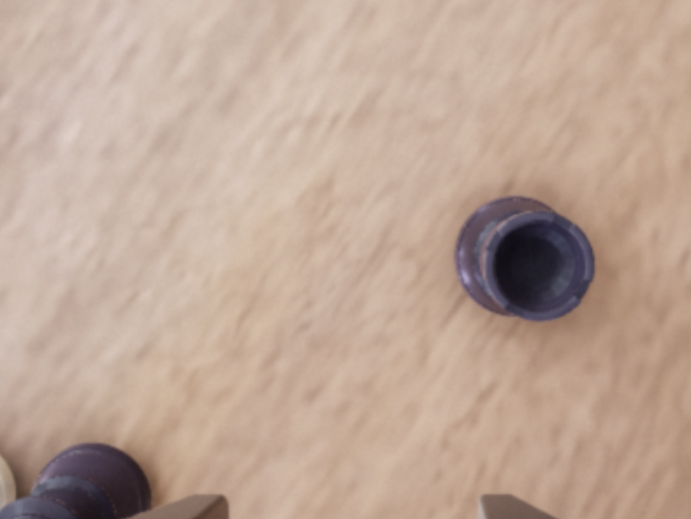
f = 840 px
| sensor-to-spot at (347, 451) distance | 160 mm |
| the spot at (7, 431) camera distance | 166 mm |
| viewer distance to the spot at (505, 435) | 157 mm |
| lens-to-spot at (589, 197) distance | 153 mm |
| the spot at (80, 305) depth (from camera) | 163 mm |
| the spot at (371, 9) z distance from camera | 155 mm |
| the spot at (596, 431) z-depth | 155 mm |
| range the spot at (347, 451) to the spot at (7, 431) | 64 mm |
